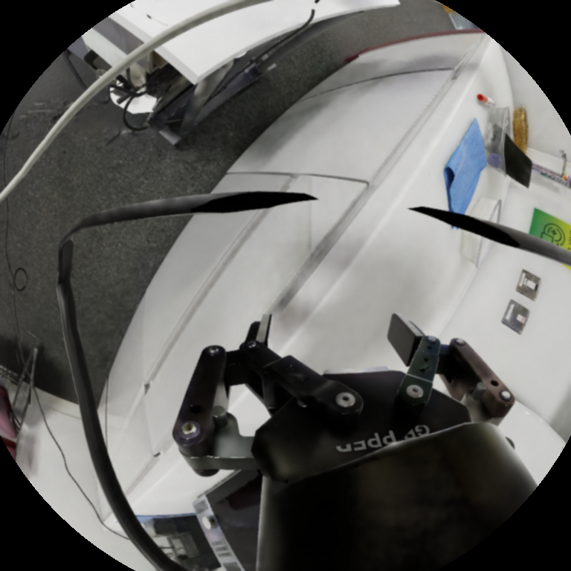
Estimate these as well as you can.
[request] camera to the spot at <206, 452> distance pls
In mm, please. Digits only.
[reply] 54
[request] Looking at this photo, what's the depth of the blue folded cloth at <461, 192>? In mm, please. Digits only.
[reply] 267
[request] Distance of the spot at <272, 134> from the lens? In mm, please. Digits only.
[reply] 656
